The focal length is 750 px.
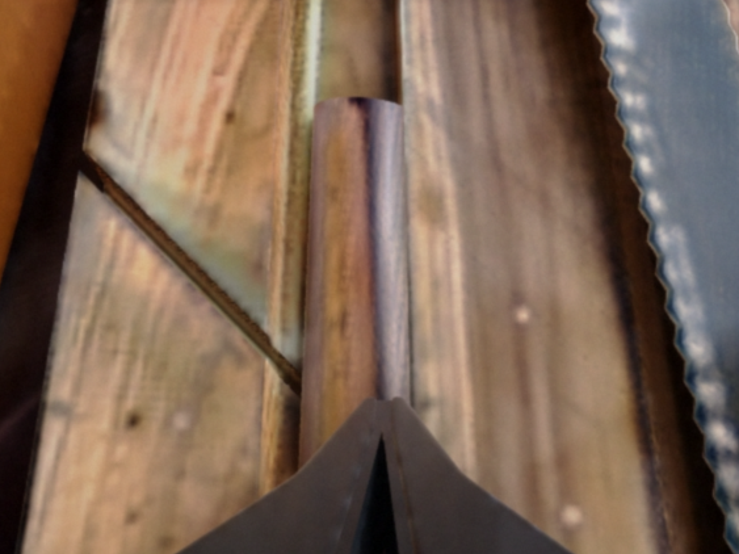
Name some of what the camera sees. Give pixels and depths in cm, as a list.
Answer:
- wooden strip [366, 221]: 12.4 cm

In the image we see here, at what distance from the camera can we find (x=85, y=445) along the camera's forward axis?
112 mm

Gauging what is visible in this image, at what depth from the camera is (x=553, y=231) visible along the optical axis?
0.124 m

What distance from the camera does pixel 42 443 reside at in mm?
112

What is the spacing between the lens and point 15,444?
157 millimetres

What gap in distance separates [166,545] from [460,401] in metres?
0.047

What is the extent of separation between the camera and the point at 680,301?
4.43 inches

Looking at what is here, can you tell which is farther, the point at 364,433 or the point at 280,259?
the point at 280,259

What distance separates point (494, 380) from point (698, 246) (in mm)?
38

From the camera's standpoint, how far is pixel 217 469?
0.363 feet

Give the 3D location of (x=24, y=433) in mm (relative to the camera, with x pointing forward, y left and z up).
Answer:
(158, 71, -32)

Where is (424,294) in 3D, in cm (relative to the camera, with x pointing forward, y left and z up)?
(12.1, -0.9, -0.3)

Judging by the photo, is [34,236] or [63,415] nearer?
[63,415]

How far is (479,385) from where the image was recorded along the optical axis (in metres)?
0.115

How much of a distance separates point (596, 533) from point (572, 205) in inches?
2.07

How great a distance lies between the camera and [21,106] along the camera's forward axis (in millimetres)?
174

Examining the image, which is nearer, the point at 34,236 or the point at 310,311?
the point at 310,311

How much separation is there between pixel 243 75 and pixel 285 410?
0.197 ft
